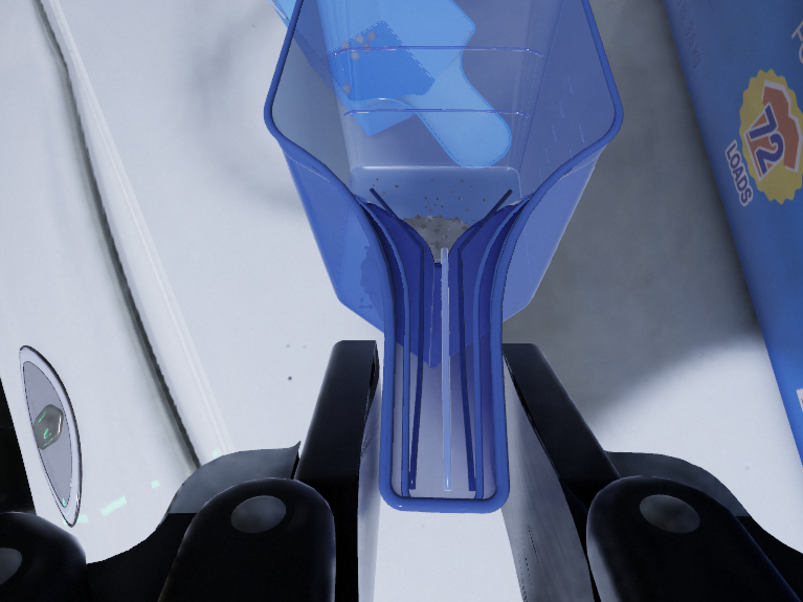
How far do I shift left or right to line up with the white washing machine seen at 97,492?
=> 145 mm to the left.
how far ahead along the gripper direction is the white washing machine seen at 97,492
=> That'd be 154 mm.
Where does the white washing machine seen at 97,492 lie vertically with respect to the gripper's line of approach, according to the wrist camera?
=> Estimate: 130 mm down.
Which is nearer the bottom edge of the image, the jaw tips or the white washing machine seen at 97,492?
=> The white washing machine seen at 97,492 is closer to the bottom edge than the jaw tips.
